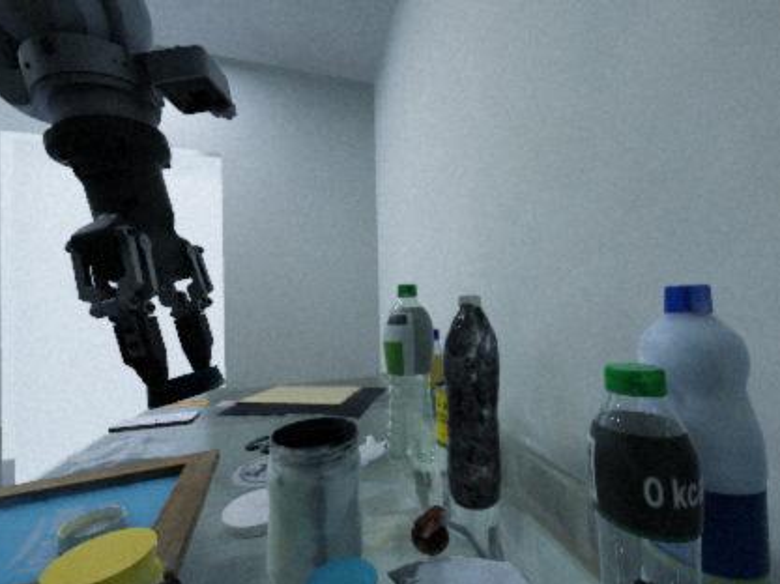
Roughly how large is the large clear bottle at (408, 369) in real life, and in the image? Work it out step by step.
Physical size ≈ 26.7 cm
Edges: (407, 297), (410, 469)
Size in the image = sqrt((410 - 407)^2 + (469 - 297)^2) = 172 px
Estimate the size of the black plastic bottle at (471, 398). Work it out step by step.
Physical size ≈ 24.9 cm
Edges: (468, 307), (475, 510)
Size in the image = sqrt((475 - 468)^2 + (510 - 307)^2) = 203 px
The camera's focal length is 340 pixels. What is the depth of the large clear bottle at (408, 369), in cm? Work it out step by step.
Distance from the camera = focal length * physical size / size in the image = 340 * 26.7 / 172 = 52.8 cm
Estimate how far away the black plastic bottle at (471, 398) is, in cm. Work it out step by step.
Distance from the camera = focal length * physical size / size in the image = 340 * 24.9 / 203 = 41.7 cm
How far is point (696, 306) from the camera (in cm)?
25.9
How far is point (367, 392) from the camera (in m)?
1.002
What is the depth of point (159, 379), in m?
0.232
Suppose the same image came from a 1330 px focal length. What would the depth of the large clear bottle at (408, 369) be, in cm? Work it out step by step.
Distance from the camera = focal length * physical size / size in the image = 1330 * 26.7 / 172 = 206.5 cm
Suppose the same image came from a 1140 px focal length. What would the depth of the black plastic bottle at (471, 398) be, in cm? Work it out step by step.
Distance from the camera = focal length * physical size / size in the image = 1140 * 24.9 / 203 = 139.8 cm
